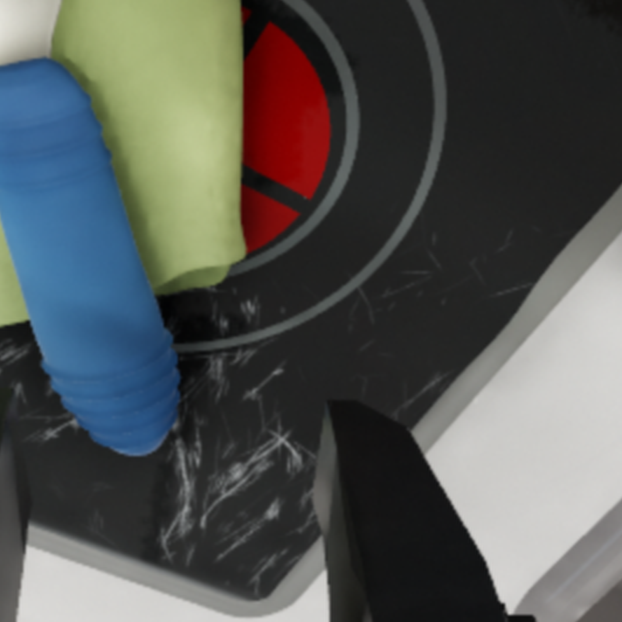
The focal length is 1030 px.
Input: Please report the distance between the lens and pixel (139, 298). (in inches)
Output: 7
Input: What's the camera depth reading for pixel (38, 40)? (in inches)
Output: 6
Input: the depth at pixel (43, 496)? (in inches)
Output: 8
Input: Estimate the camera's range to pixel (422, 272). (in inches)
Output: 8
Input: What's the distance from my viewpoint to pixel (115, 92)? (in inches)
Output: 6
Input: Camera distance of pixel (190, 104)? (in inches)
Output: 6
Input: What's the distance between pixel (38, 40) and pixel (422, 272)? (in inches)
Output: 3
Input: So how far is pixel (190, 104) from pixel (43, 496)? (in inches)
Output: 4
